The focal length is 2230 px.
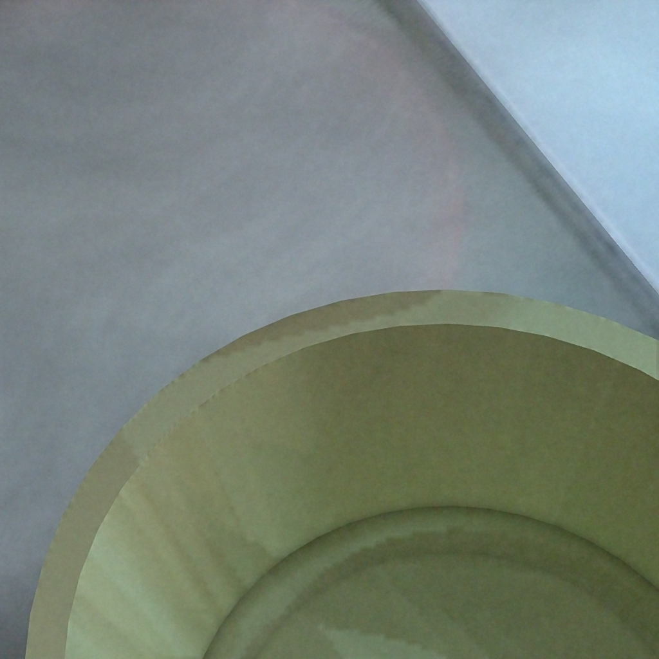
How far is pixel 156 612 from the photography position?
830 millimetres

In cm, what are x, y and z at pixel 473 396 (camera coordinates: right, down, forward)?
(5.4, 2.5, 83.6)

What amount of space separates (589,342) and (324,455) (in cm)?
12.0

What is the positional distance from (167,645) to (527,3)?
35.3 cm

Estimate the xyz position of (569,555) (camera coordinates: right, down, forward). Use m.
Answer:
(0.096, 0.090, 0.891)

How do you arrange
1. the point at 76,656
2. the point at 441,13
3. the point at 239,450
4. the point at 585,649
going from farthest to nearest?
the point at 441,13 > the point at 585,649 > the point at 239,450 > the point at 76,656

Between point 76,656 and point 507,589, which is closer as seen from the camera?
point 76,656

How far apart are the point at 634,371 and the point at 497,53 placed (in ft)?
0.845

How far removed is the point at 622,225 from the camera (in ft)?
3.165

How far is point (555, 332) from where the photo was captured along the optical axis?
79.7cm

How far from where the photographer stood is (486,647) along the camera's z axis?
0.883 meters

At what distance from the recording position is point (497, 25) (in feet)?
3.321

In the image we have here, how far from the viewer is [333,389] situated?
0.825 metres

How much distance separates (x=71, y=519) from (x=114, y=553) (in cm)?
2.4

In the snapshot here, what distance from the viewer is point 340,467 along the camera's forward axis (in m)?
0.865

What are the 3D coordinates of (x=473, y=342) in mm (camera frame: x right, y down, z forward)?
(52, 5, 809)

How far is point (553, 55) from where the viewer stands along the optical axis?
1003 mm

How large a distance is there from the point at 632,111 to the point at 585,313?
0.214 metres

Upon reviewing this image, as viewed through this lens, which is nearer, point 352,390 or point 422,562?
point 352,390

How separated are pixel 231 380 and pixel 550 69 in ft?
0.914

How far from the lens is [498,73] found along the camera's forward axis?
3.287 ft

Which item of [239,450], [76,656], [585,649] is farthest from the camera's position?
[585,649]
